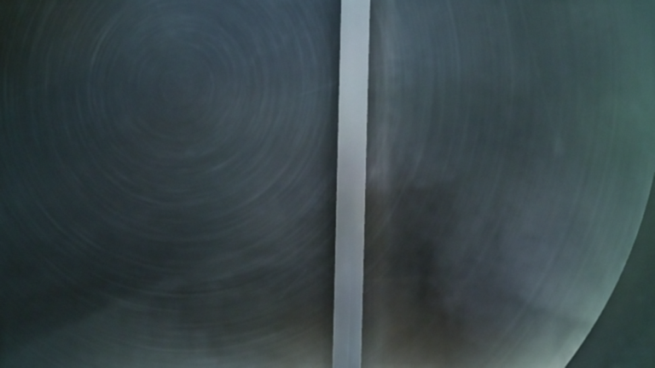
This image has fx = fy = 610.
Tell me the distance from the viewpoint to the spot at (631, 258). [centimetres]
Approximately 12cm
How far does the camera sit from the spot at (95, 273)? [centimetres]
Approximately 14cm
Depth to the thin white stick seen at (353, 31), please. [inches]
Approximately 4in
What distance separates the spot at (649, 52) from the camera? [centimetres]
Approximately 12cm
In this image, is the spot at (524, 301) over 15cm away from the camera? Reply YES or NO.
NO
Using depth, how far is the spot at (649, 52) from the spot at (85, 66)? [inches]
Approximately 5in
